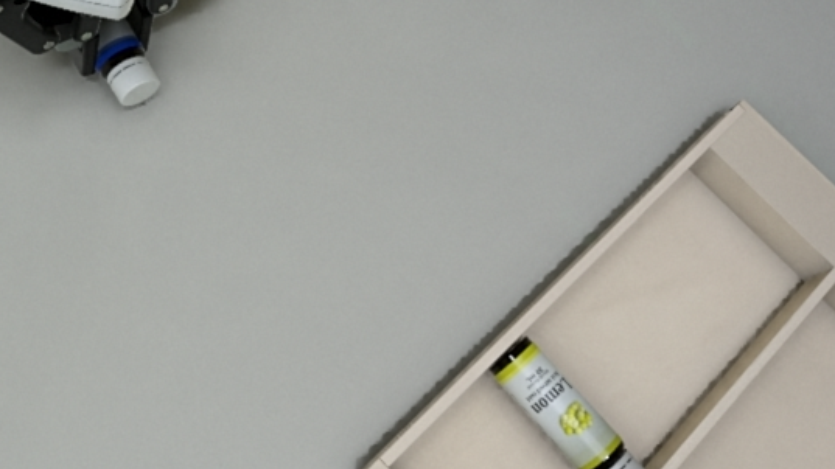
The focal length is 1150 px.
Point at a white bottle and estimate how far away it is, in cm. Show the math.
Position in the image: (583, 420)
Edge pixels: (539, 426), (578, 391)
Span in pixels = √((578 - 539)² + (426 - 391)²) = 52 px
Actual span ≈ 2.3 cm
Distance from the camera = focal length · actual span / span in pixels = 1150 · 2.3 / 52 = 50.9 cm
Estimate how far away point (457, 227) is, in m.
0.55
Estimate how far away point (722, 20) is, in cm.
63.9
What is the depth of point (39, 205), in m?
0.52
